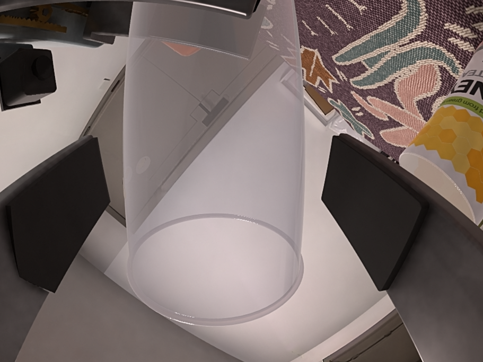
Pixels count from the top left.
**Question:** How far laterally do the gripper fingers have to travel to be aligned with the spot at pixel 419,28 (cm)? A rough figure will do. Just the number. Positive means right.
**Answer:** +16

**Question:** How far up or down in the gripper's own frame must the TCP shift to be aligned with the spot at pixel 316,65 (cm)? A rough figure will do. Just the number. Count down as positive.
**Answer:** -6

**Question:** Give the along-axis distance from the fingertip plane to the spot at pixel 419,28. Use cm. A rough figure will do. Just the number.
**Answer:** 8

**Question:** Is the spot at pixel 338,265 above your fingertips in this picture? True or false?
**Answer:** False

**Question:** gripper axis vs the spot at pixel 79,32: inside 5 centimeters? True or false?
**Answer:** False

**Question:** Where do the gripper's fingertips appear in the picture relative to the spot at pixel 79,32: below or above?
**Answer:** Below

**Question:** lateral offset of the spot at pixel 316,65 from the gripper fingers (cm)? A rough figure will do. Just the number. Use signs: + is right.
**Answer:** +17

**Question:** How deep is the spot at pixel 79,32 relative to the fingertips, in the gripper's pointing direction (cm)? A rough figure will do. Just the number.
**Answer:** 6

